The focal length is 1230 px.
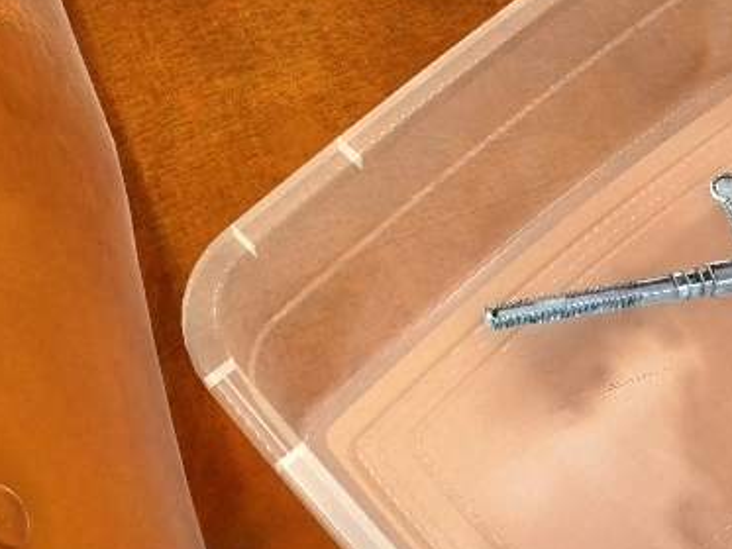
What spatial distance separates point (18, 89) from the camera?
550 millimetres

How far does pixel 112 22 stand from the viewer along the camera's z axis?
791 millimetres

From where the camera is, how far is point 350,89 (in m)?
0.74

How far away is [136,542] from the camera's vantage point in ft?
1.55

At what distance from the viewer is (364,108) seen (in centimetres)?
73.4

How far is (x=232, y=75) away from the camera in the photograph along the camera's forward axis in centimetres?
75.6
